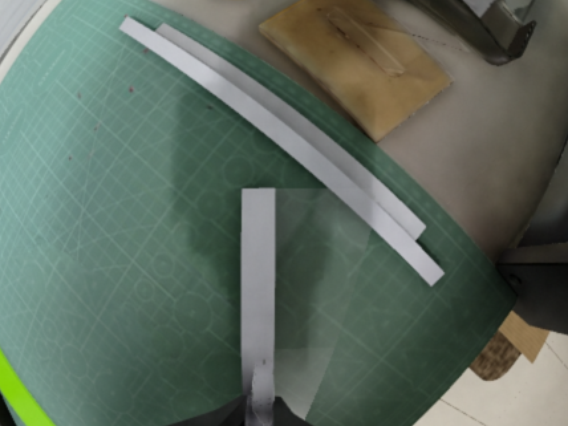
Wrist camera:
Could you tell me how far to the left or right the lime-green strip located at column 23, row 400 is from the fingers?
Left 23.0 cm

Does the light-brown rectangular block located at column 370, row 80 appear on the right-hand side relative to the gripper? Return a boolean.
True

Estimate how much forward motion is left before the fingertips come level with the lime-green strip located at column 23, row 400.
Approximately 3.3 cm

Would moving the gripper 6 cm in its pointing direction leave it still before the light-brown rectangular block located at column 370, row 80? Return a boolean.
False

